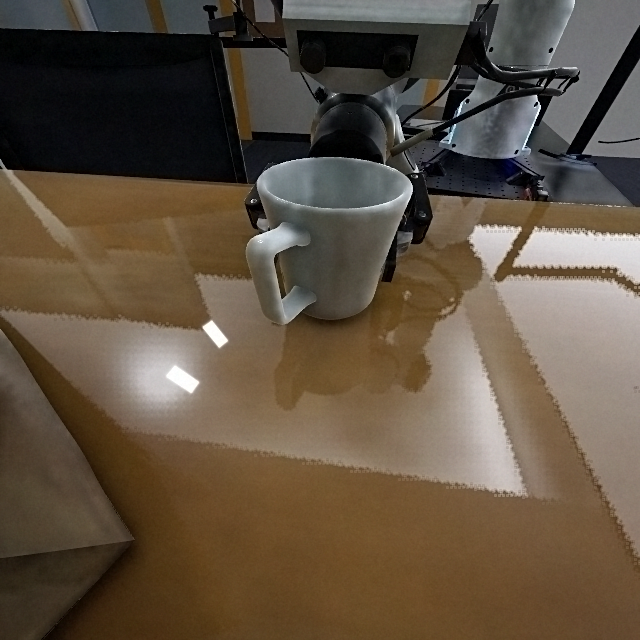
Which of the point at (333, 94) and the white mug located at (334, 221) is the camera farther from? Return JSON.
Answer: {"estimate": "point at (333, 94)"}
What's the distance to the point at (338, 19) from the camera position? Use millimetres. Return JSON.
Answer: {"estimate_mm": 190}
For this image, is the point at (46, 602) less than 63 mm away from the camera? Return JSON.
Answer: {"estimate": false}
Measure the straight-line distance from the white mug located at (334, 221) to the point at (96, 630). Use millimetres. Return JSON.
Answer: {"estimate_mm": 189}
